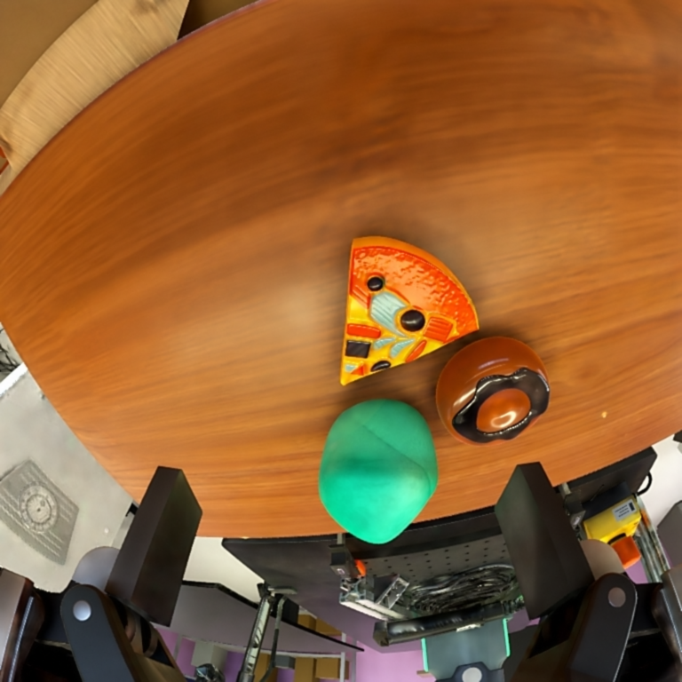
The Euclidean distance from the toy pizza slice at [396, 273] to the brown round toy donut at [477, 405] measures 72 millimetres.
The scene depth at the brown round toy donut at [477, 405] is 146 millimetres.
The additional distance from the camera to pixel [50, 358], beyond the toy pizza slice at [396, 273], is 53 millimetres.
The direct distance between the green ball at [392, 485] and pixel [670, 347] works out to 212 millimetres.
The distance separating pixel [201, 45] and pixel [408, 473] is roughly 205 millimetres.
Of pixel [72, 226] and pixel [460, 603], nearest the camera position is pixel [72, 226].
The distance from the camera to the green ball at [392, 485] comes out to 135 millimetres.
